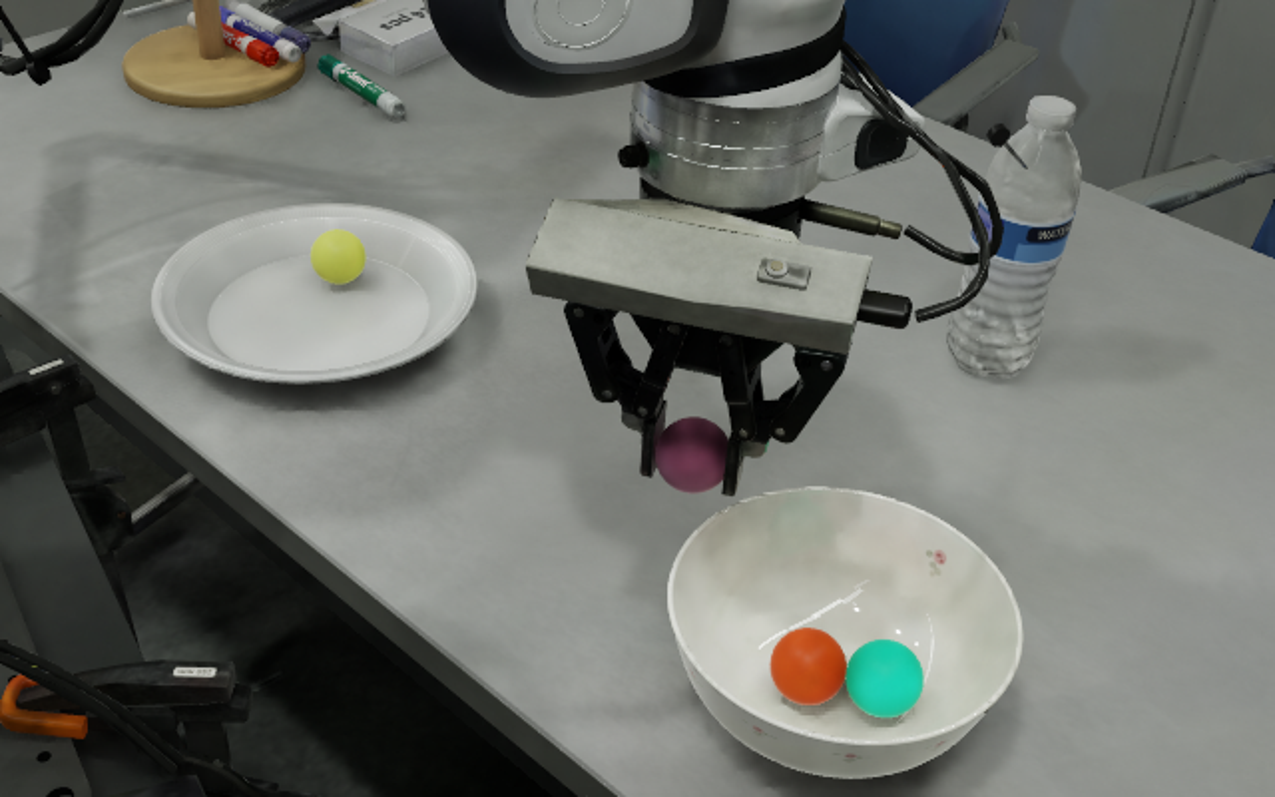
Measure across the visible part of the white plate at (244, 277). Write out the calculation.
Actual size ≈ 22.4 cm
Edges: (151, 293), (476, 293)
Size in the image = 476 - 151 = 325 px
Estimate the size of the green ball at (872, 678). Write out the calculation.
Actual size ≈ 4.0 cm
Edges: (844, 678), (923, 678)
Size in the image = 923 - 844 = 79 px
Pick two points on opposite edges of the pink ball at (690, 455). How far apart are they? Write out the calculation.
Actual size ≈ 3.9 cm
Edges: (686, 491), (695, 416)
Size in the image = √((695 - 686)² + (491 - 416)²) = 76 px
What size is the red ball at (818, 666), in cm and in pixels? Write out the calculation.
Actual size ≈ 4.0 cm
Edges: (768, 666), (846, 666)
Size in the image = 846 - 768 = 78 px
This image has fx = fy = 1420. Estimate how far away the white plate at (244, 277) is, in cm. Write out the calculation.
Depth = focal length · actual size / size in the image = 1420 · 22.4 / 325 = 97.9 cm
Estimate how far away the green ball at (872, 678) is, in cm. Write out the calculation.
Depth = focal length · actual size / size in the image = 1420 · 4.0 / 79 = 71.9 cm
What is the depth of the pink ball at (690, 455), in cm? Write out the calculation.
Depth = focal length · actual size / size in the image = 1420 · 3.9 / 76 = 72.9 cm
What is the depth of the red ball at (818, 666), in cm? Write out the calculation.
Depth = focal length · actual size / size in the image = 1420 · 4.0 / 78 = 72.8 cm
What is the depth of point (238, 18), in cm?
134.9
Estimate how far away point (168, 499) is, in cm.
171.5
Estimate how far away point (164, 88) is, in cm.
126.4
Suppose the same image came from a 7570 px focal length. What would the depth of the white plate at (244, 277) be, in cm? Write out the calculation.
Depth = focal length · actual size / size in the image = 7570 · 22.4 / 325 = 521.7 cm
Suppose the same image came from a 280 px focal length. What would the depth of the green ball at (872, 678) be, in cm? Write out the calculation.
Depth = focal length · actual size / size in the image = 280 · 4.0 / 79 = 14.2 cm
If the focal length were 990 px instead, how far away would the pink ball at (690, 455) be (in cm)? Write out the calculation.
Depth = focal length · actual size / size in the image = 990 · 3.9 / 76 = 50.8 cm
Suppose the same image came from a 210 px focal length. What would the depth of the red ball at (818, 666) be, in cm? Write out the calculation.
Depth = focal length · actual size / size in the image = 210 · 4.0 / 78 = 10.8 cm
